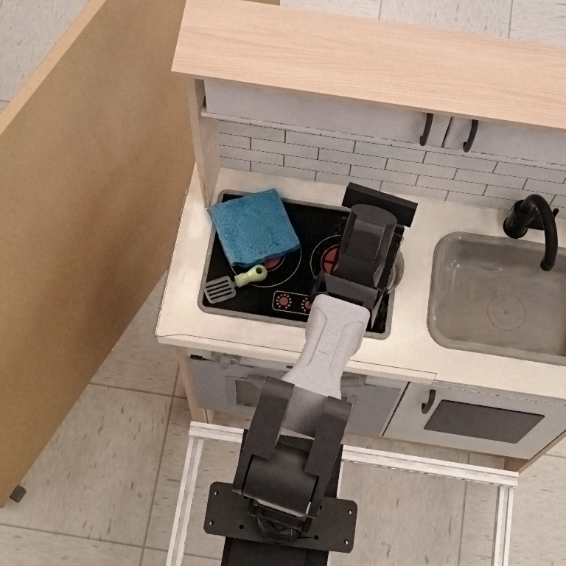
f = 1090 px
width of the blue folded cloth at 261,222: 0.1 metres
depth reading for the slotted spatula at 249,276: 1.6 metres
